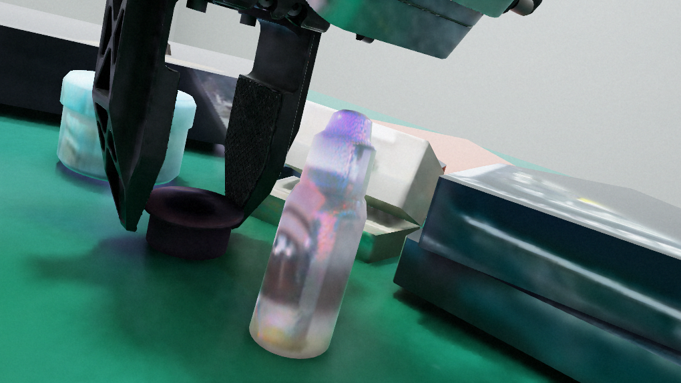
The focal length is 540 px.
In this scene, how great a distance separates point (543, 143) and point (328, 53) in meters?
0.760

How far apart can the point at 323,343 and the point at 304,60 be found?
88 mm

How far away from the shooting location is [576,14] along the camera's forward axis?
128.2cm

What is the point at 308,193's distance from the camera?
0.440 ft

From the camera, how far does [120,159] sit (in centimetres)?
15.2

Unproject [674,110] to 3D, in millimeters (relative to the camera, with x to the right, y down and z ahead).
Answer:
(726, -176, 1168)

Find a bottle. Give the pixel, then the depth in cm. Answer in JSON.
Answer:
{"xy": [294, 329], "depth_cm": 13.2}

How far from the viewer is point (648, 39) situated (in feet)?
3.912

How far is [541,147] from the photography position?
4.421ft

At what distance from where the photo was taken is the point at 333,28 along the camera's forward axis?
1.735 meters

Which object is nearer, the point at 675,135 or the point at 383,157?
the point at 383,157

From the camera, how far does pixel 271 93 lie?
0.574 ft

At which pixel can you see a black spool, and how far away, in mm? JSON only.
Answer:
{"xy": [191, 236], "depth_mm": 168}

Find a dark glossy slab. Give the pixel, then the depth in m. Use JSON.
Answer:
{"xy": [525, 231], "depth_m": 0.153}

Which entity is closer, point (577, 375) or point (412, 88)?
point (577, 375)

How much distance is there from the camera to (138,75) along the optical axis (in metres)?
0.146

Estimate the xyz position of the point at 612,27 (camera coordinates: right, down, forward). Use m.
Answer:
(0.625, -0.377, 1.236)

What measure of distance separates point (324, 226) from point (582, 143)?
1301 millimetres

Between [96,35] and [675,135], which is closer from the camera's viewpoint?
[96,35]

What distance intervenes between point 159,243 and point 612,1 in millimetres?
1342
